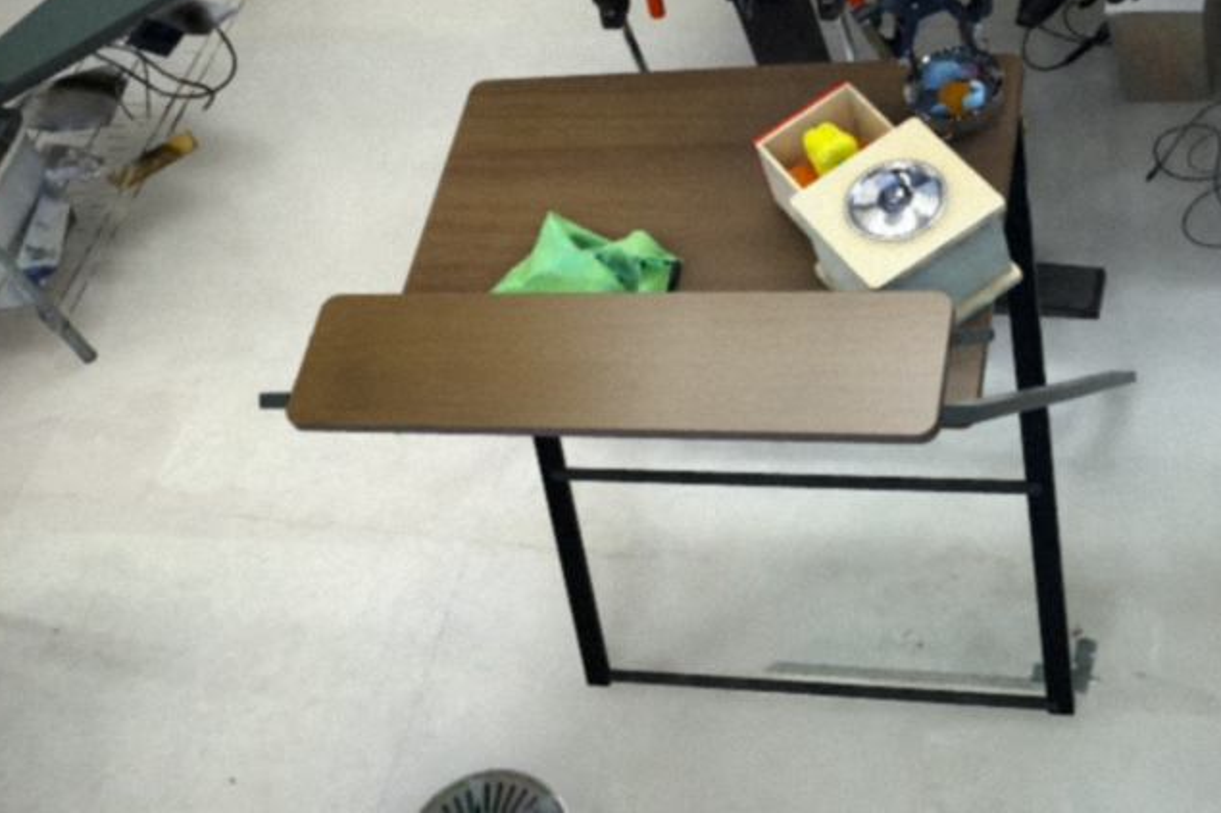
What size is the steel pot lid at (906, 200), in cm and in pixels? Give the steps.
Real size ≈ 9.7 cm
Edge pixels: (844, 200), (947, 200)
Size in the image = 947 − 844 = 103 px
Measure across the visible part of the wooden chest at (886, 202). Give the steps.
Real size ≈ 26.8 cm
Edge pixels: (815, 100), (966, 318)
Size in the image = √((966 − 815)² + (318 − 100)²) = 265 px
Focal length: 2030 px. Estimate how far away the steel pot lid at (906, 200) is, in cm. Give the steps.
Distance from the camera = focal length × real size / size in the image = 2030 × 9.7 / 103 = 191.2 cm
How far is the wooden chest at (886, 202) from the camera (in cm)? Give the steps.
Distance from the camera = focal length × real size / size in the image = 2030 × 26.8 / 265 = 205.3 cm
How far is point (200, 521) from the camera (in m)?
2.987
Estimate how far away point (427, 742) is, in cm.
263.7
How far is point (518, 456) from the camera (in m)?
2.874
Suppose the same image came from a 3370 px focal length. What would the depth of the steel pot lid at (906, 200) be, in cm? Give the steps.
Distance from the camera = focal length × real size / size in the image = 3370 × 9.7 / 103 = 317.4 cm
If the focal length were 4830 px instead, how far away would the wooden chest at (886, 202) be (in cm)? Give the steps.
Distance from the camera = focal length × real size / size in the image = 4830 × 26.8 / 265 = 488.5 cm
